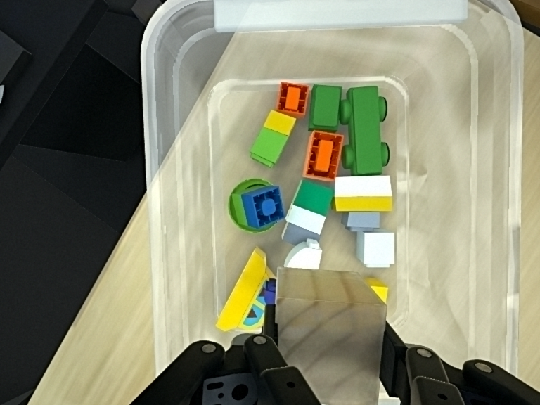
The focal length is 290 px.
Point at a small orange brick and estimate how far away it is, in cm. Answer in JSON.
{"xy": [294, 93], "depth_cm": 32.4}
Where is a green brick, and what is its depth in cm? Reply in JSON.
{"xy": [320, 121], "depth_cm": 32.1}
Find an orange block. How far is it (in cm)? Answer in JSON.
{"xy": [318, 147], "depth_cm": 31.0}
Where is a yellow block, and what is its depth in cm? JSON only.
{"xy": [252, 283], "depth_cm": 32.5}
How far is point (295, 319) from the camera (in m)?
0.132
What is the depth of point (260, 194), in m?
0.278
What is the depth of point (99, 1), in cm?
34.3
